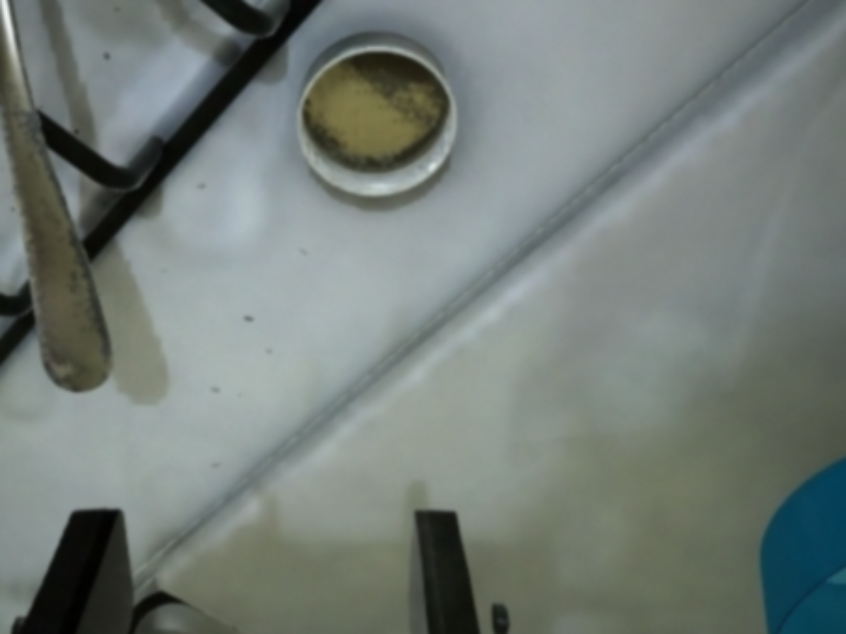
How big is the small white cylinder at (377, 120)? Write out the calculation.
Real size ≈ 4.5 cm
Endpoints: (377, 32), (377, 195)
Size in pixels = 195 - 32 = 163 px
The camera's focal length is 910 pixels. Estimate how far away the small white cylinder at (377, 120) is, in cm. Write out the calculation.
Depth = focal length * real size / size in pixels = 910 * 4.5 / 163 = 25.1 cm
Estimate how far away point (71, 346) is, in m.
0.245
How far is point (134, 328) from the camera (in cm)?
30.6
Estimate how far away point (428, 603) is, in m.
0.119
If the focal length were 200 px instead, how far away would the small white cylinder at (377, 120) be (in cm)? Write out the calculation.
Depth = focal length * real size / size in pixels = 200 * 4.5 / 163 = 5.5 cm
